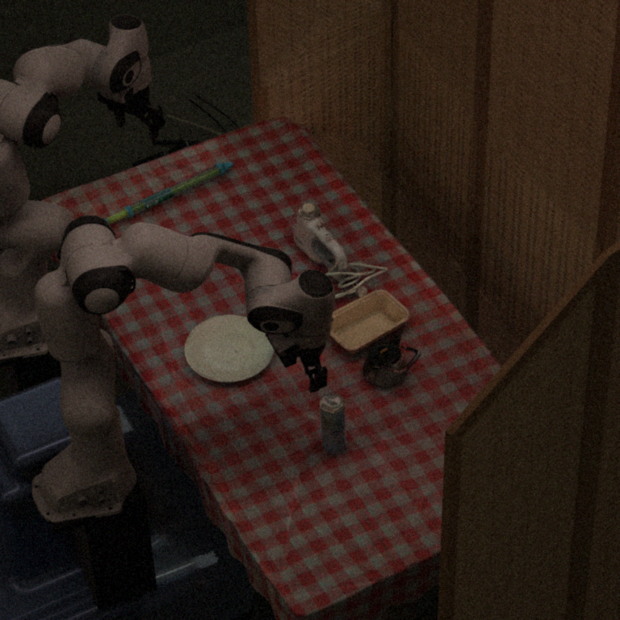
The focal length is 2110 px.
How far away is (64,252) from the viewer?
408.8cm

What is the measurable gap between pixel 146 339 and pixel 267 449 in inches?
17.12

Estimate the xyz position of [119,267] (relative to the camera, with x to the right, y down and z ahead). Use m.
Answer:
(-0.364, -0.081, 4.013)

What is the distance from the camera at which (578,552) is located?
14.166ft

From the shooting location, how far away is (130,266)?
4.040 meters

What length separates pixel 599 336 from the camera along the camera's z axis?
12.484ft

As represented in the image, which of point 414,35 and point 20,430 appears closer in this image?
point 20,430

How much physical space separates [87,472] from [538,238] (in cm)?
127.4

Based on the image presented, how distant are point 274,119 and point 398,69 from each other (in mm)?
377

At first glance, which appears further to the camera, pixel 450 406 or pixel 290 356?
pixel 450 406

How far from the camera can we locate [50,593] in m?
4.798

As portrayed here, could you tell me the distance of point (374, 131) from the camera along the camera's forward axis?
5.753 m

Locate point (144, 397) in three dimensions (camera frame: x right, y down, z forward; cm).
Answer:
(-38.0, 20.1, 482.3)

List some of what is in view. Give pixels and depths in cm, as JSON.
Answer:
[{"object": "beige rectangular food box", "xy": [350, 324], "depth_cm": 485.7}, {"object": "toy water pump", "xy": [150, 201], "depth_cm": 511.6}, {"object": "white round plate", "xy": [240, 348], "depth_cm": 481.1}, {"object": "white handheld appliance", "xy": [315, 228], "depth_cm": 495.4}, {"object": "blue grey cylinder", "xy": [328, 412], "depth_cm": 450.0}, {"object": "dark grey teapot", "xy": [375, 371], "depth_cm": 470.3}]

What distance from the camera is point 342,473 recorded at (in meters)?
4.565

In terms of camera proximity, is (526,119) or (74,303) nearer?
(74,303)

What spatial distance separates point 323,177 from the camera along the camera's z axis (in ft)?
17.066

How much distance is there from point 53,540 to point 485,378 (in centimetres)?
104.2
